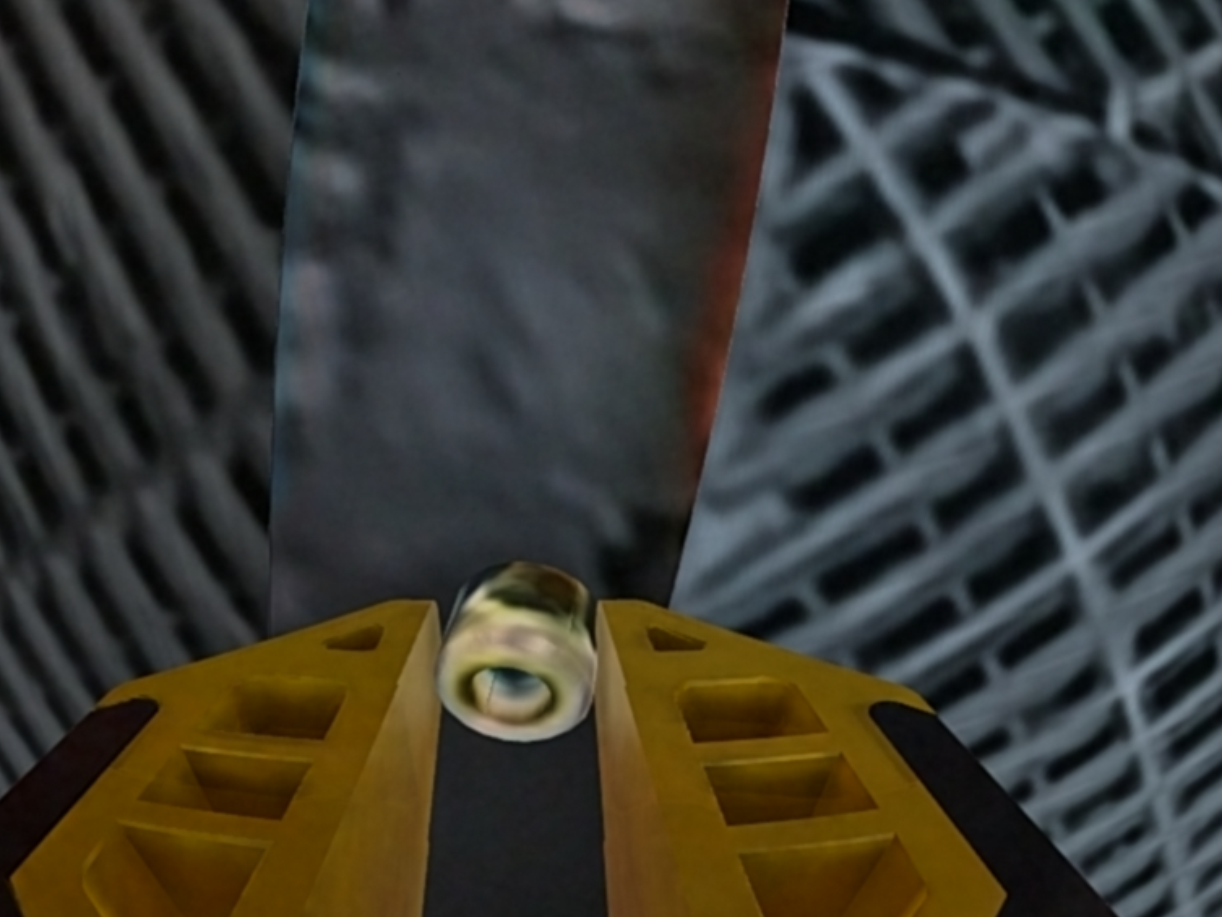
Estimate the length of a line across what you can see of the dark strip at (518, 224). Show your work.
Real size ≈ 6.4 cm
Opposite edges: (285, 199), (749, 250)
Size in pixels = sqrt((749 - 285)^2 + (250 - 199)^2) = 467 px
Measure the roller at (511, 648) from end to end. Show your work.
Real size ≈ 1.7 cm
Opposite edges: (446, 630), (595, 672)
Size in pixels = sqrt((595 - 446)^2 + (672 - 630)^2) = 155 px
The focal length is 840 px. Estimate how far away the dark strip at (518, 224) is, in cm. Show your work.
Depth = focal length * real size / size in pixels = 840 * 6.4 / 467 = 11.5 cm
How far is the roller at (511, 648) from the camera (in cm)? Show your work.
Depth = focal length * real size / size in pixels = 840 * 1.7 / 155 = 9.2 cm
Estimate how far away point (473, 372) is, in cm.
11.3
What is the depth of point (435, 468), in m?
0.11
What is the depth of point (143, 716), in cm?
6.1
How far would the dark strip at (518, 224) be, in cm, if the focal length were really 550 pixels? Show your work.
Depth = focal length * real size / size in pixels = 550 * 6.4 / 467 = 7.5 cm
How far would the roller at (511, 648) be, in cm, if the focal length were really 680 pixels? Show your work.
Depth = focal length * real size / size in pixels = 680 * 1.7 / 155 = 7.5 cm
